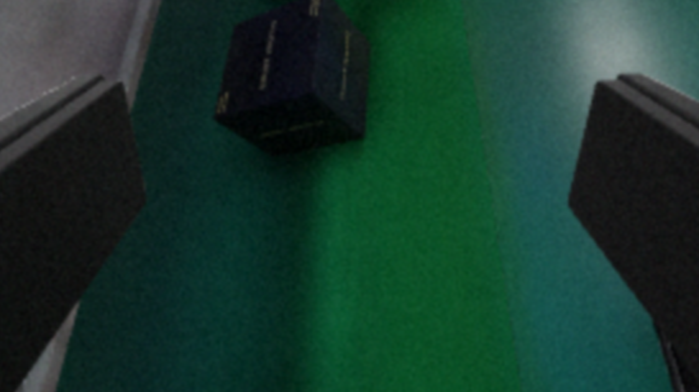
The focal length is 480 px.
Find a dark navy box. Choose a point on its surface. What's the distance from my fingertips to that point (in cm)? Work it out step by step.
Where the fingertips would meet: at (354, 144), depth ≈ 7.7 cm
Dark navy box: at (275, 103), depth ≈ 33.0 cm
Forward = object depth - fingertip depth = 33.0 - 7.7 = 25.3 cm
Right of the fingertips ≈ -3.9 cm
Down from the fingertips ≈ -2.4 cm
Straight-line distance = √(forward² + right² + down²) = √(25.3² + (-3.9)² + (-2.4)²) = 25.7 cm
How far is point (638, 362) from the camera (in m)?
0.22
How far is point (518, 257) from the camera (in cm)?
26.9
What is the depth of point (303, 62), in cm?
33.1
